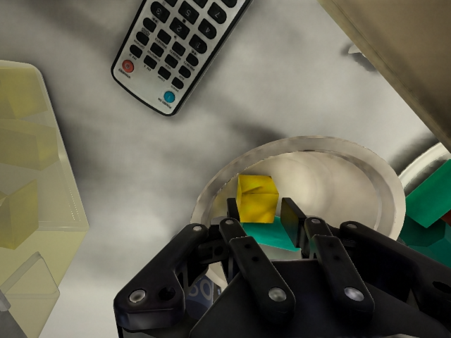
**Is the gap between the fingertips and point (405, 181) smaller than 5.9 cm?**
Nope

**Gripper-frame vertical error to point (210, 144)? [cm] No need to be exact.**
Up by 5 cm

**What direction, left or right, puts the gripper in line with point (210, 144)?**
Left

